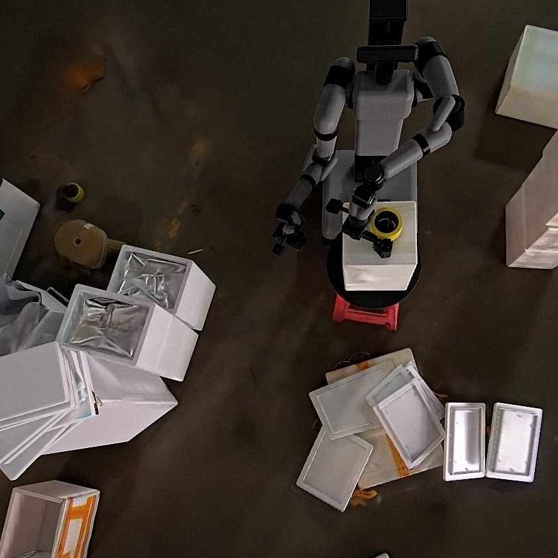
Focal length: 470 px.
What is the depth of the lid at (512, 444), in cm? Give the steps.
True size ≈ 34.8 cm
Opposite edges: (508, 479), (518, 405)
Size in pixels = √((518 - 508)² + (479 - 405)²) = 75 px
Distance from the camera = focal length · true size / size in pixels = 470 · 34.8 / 75 = 218.1 cm
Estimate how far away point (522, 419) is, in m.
2.27
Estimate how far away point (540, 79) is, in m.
2.39
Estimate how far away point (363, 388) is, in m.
2.28
